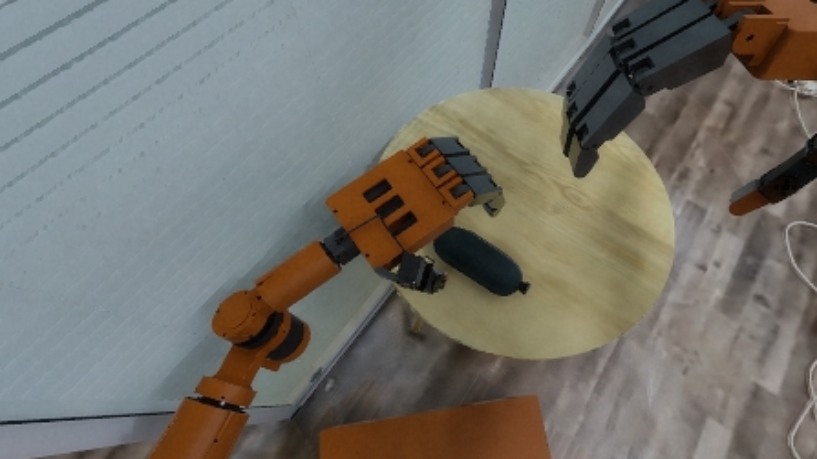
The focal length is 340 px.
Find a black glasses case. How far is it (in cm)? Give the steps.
Pixel: (472, 253)
Edge pixels: (471, 279), (493, 245)
Size in the image = sqrt((493 - 471)**2 + (279 - 245)**2) = 40 px
Real size ~ 6.9 cm
Distance = focal length * real size / size in the image = 340 * 6.9 / 40 = 58.6 cm
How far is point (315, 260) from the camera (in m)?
0.408
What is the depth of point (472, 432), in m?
0.891
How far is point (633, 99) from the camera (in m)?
0.296
